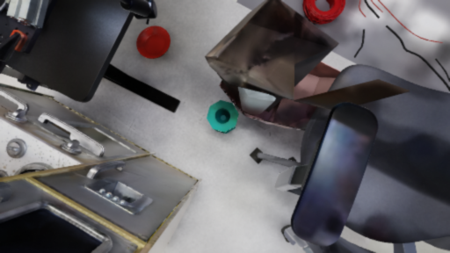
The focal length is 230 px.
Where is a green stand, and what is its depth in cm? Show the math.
Pixel: (222, 110)
Edge pixels: (208, 112), (237, 120)
Size in pixels = √((237 - 208)² + (120 - 112)²) = 30 px
Actual size ≈ 12.4 cm
Depth = focal length · actual size / size in pixels = 230 · 12.4 / 30 = 95.1 cm
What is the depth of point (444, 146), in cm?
68.0
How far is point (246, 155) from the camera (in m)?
1.169
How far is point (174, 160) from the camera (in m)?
1.178
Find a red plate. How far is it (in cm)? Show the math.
Pixel: (157, 36)
Edge pixels: (141, 54), (166, 29)
Size in pixels = √((166 - 141)² + (54 - 29)²) = 35 px
Actual size ≈ 17.6 cm
Depth = focal length · actual size / size in pixels = 230 · 17.6 / 35 = 115.7 cm
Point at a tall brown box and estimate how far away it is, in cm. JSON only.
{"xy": [266, 54], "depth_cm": 65.1}
